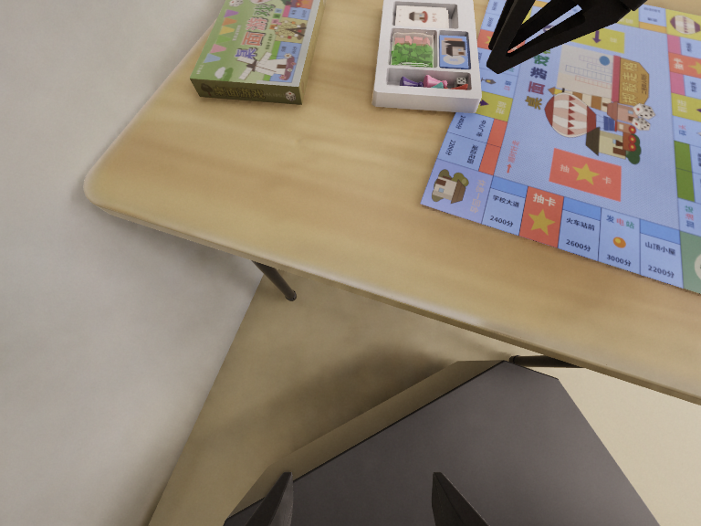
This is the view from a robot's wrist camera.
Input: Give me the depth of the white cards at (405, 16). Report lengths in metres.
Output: Approx. 0.328 metres
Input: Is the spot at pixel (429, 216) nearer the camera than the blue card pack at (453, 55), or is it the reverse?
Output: The spot at pixel (429, 216)
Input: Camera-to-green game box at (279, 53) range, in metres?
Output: Approx. 0.293 metres
